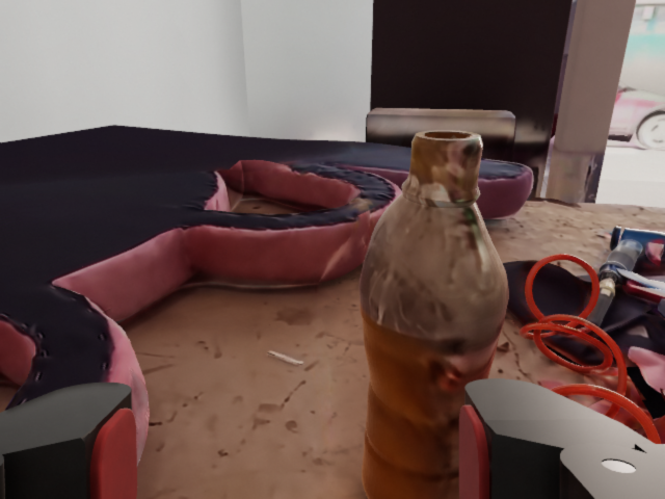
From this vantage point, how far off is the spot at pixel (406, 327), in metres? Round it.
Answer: 0.25 m
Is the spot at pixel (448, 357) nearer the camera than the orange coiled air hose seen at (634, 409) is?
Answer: yes
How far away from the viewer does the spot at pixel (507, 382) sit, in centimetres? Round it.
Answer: 16 cm
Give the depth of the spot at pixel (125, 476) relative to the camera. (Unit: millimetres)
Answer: 139 mm
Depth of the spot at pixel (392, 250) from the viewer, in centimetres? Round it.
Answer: 25 cm
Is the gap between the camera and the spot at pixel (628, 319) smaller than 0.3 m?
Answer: no
